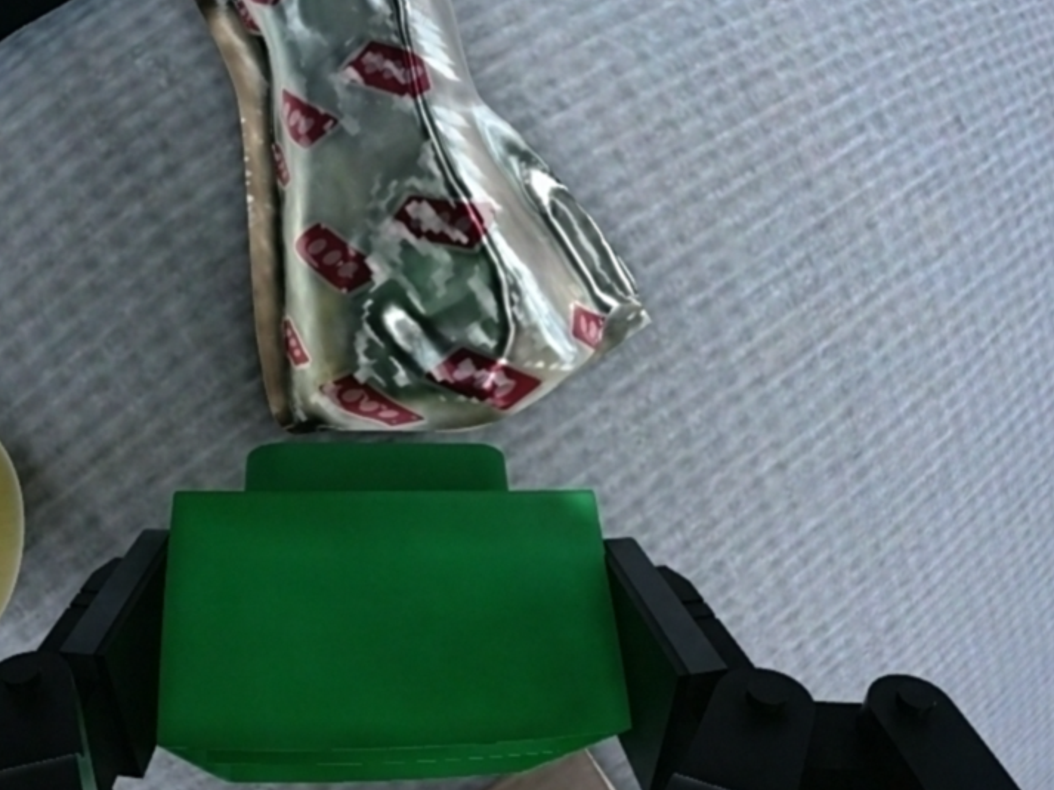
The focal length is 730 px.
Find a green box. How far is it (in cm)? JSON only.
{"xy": [312, 567], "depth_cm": 9.9}
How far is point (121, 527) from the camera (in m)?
0.21
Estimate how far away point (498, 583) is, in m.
0.10
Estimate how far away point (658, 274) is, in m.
0.21
